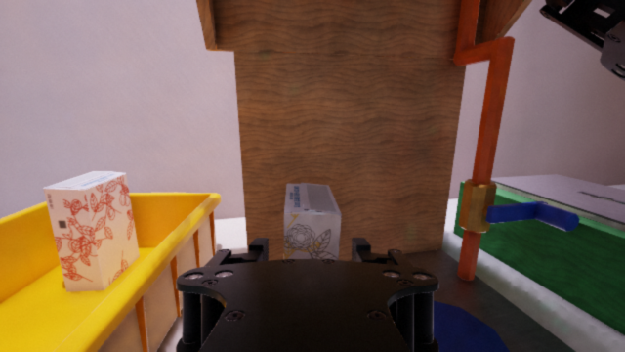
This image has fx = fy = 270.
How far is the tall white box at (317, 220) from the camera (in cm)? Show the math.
Actual size ≈ 3.4 cm
Edge pixels: (284, 220), (340, 221)
Size in the image = sqrt((340 - 284)^2 + (221 - 220)^2) = 56 px
Depth = focal length * actual size / size in the image = 270 * 3.4 / 56 = 16.4 cm
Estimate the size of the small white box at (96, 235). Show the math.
Actual size ≈ 11.1 cm
Edge pixels: (83, 174), (108, 286)
Size in the image = sqrt((108 - 83)^2 + (286 - 174)^2) = 115 px
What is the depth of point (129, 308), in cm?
14.5
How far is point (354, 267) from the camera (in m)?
0.102
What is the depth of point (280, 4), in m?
0.215
